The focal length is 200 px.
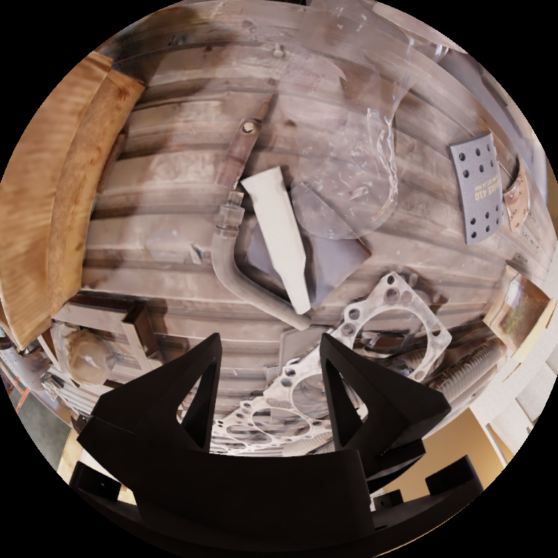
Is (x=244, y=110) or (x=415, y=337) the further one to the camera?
(x=415, y=337)

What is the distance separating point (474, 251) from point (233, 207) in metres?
0.53

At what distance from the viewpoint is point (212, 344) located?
0.302ft

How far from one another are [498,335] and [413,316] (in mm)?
405

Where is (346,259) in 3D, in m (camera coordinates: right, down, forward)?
(0.094, -0.028, 0.274)

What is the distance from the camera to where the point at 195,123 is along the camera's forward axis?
181 millimetres

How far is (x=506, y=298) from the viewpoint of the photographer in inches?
13.13

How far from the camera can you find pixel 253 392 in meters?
0.43

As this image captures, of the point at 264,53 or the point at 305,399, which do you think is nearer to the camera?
the point at 264,53

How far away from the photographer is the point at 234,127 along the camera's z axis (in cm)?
19.3

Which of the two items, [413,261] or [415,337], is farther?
[415,337]

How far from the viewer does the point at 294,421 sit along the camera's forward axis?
0.54m

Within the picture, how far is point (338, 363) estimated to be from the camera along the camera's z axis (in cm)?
8.2

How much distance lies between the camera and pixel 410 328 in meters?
0.38

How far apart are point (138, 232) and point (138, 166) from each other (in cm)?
9.1

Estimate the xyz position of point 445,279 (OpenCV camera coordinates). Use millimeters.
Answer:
(368, 1, 343)

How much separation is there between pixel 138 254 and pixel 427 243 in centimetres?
47.5
